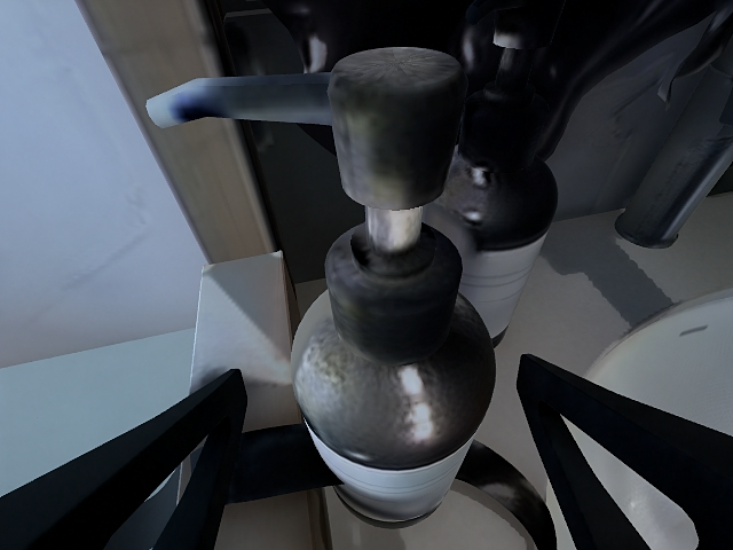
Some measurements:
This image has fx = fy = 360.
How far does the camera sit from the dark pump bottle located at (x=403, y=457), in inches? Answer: around 3.4 inches
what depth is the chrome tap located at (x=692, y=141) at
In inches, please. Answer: around 8.7 inches
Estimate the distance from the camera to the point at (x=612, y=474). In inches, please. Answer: around 10.9 inches
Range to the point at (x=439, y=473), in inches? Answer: around 4.1 inches
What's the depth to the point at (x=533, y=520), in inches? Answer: around 5.9 inches
